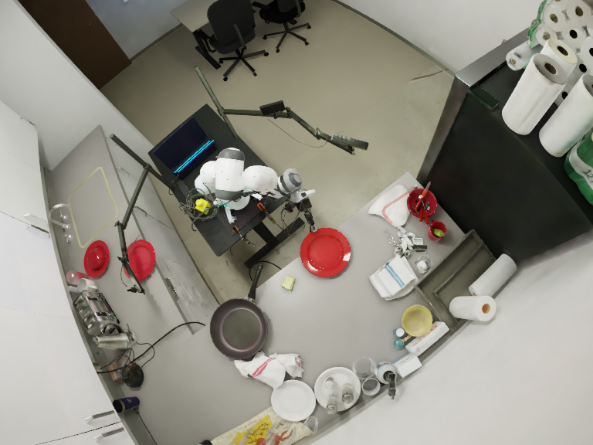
From where this photo was taken, how far away is the paper towel roll near (577,103)?
(1) 0.56 m
(2) 0.83 m
1

Ranking the drawer near (194,306) and the spot at (411,206) by distance from the camera, which comes out farther?
(1) the drawer near (194,306)
(2) the spot at (411,206)
1

In this picture, how far from the camera is the white red striped towel near (387,205)?
(1) 0.85 m
(2) 2.87 m
(3) 1.57 m
3

